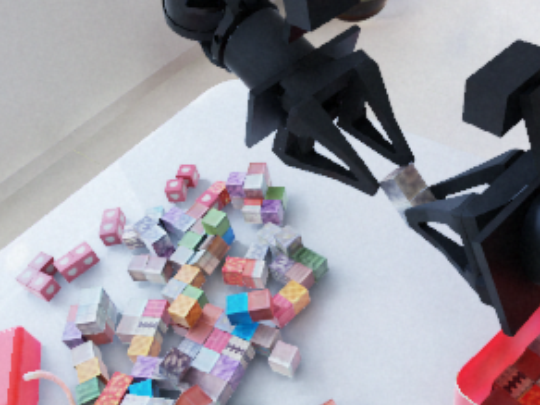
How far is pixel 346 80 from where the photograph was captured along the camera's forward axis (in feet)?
1.261

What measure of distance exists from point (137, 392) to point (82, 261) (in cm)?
18.4

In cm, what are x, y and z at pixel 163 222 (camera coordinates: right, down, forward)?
(-11.9, 2.3, 61.0)

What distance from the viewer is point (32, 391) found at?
49.5 centimetres

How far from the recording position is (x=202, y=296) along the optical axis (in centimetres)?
52.3

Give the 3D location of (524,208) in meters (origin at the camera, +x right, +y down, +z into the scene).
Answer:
(0.132, 0.003, 0.270)

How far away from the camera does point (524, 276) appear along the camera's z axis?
0.278 m

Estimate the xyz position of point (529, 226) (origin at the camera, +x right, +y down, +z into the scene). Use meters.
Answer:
(0.134, 0.012, 0.268)

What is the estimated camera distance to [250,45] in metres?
0.388

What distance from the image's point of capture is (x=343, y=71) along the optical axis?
1.224 feet

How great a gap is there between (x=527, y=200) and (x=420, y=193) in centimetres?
9.6

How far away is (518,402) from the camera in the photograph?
371 millimetres

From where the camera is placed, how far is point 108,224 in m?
0.613

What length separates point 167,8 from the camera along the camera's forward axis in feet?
1.444
